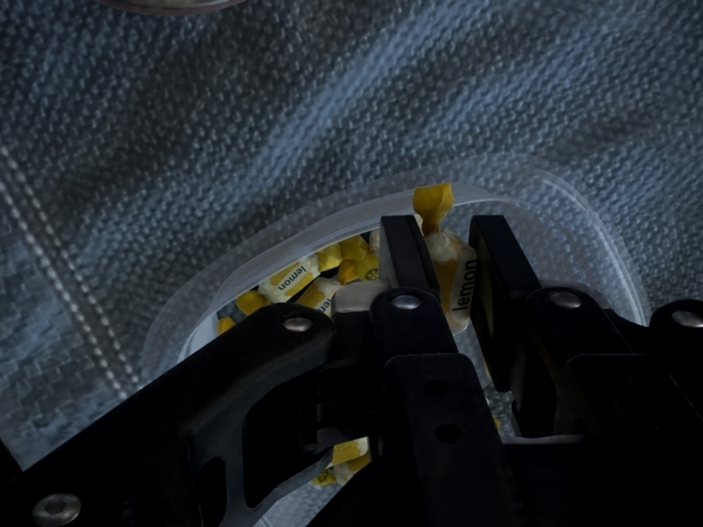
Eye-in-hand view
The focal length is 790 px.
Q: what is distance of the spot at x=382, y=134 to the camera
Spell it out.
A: two hundred ninety-eight millimetres
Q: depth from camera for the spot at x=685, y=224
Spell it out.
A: three hundred thirty-three millimetres
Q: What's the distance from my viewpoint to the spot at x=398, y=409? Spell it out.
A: ninety-seven millimetres
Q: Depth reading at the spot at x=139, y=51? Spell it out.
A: two hundred seventy-five millimetres
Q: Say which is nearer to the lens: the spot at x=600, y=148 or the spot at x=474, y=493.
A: the spot at x=474, y=493
